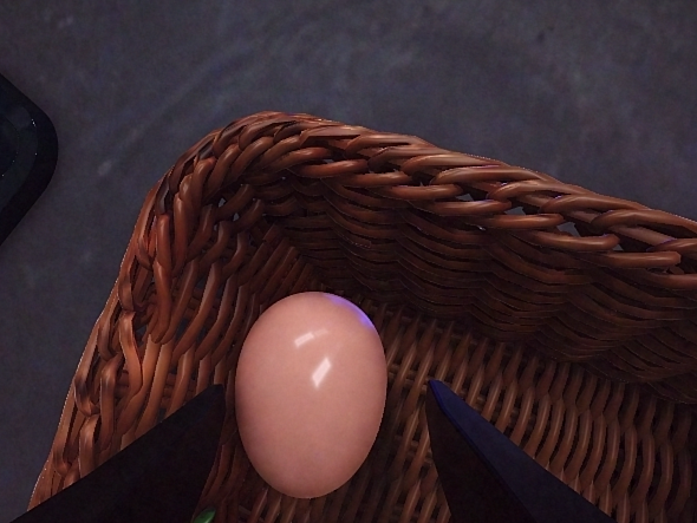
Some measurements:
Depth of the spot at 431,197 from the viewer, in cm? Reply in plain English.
The spot at 431,197 sits 8.7cm from the camera.

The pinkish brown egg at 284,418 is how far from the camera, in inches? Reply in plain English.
The pinkish brown egg at 284,418 has a depth from the camera of 3.8in.

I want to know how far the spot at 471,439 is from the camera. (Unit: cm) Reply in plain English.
In this image, the depth of the spot at 471,439 is roughly 8.0cm.

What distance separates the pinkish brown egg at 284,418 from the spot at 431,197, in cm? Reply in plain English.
The distance separating the pinkish brown egg at 284,418 and the spot at 431,197 is roughly 6.2cm.

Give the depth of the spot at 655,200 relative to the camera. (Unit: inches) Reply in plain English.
The spot at 655,200 appears at a camera distance of 5.5in.

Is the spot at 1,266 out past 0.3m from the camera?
No

